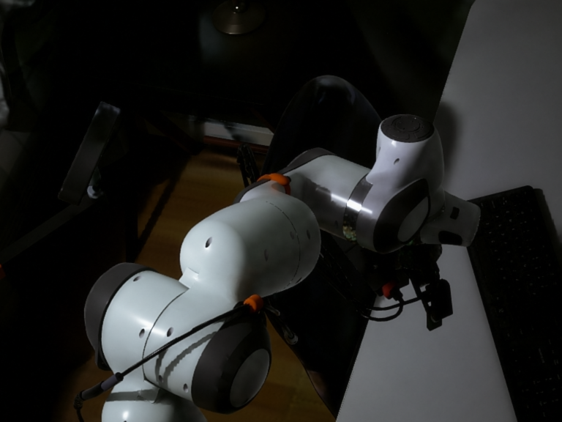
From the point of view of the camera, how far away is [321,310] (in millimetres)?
2348

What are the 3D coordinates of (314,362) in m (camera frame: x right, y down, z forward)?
(0.053, 0.242, 2.381)

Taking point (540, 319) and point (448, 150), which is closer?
point (540, 319)

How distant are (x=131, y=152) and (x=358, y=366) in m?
1.110

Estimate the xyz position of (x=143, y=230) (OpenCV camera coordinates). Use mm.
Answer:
(-327, 46, 3518)

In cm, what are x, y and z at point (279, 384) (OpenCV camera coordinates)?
(-0.2, 37.5, 321.8)

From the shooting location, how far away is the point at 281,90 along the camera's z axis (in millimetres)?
3413

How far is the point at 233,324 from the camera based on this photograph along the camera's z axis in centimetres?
154.8

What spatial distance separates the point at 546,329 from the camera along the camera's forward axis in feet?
7.761

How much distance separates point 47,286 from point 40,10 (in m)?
0.701

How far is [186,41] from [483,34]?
591 millimetres

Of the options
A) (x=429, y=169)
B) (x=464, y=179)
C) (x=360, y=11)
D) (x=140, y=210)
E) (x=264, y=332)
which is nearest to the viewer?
(x=264, y=332)

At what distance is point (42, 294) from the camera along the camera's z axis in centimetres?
343.8

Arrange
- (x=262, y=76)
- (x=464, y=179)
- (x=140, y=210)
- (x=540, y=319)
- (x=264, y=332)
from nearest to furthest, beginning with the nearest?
(x=264, y=332), (x=540, y=319), (x=464, y=179), (x=262, y=76), (x=140, y=210)

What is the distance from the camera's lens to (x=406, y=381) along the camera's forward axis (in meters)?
2.364

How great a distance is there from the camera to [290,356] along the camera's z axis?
10.690ft

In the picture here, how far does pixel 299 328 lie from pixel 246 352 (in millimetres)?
800

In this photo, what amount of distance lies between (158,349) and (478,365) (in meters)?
0.950

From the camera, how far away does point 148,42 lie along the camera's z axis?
9.747 feet

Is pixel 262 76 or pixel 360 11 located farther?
pixel 360 11

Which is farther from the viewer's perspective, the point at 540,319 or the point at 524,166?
the point at 524,166

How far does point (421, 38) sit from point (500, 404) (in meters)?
1.049

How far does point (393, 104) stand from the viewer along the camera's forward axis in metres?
3.330
